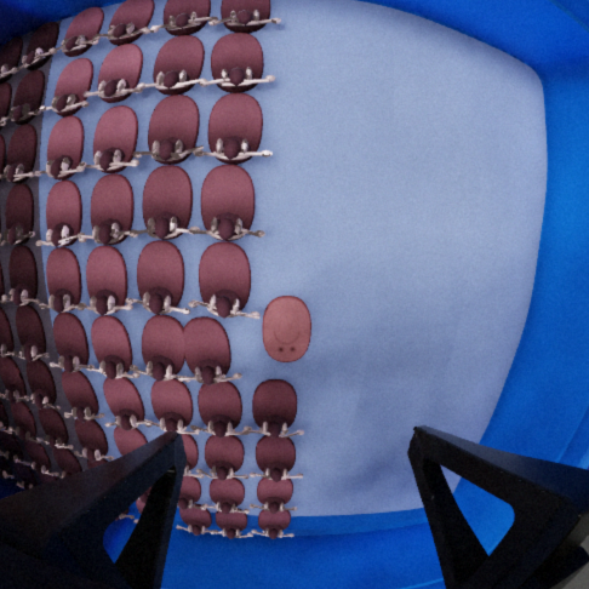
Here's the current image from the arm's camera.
Please tell me if, in the camera image, the end effector must shift up or down to be aimed at point <310, 573>.
down
Is point <310, 573> found on the right side of the jaws from the camera's view? Return a boolean.
true
What lateral offset do the fingertips have to make up to be aligned with point <86, 335> (millimeters)? Just the number. Positive means right.
-116
How far is the fingertip position from point <16, 142> (millimeters)? Just the number.
215
I want to know how far point <310, 573> is from the camera. (Unit: millimeters) Just the number.
178
how much further forward from the fingertips to point <86, 335>
(Unit: millimeters) Just the number.
59
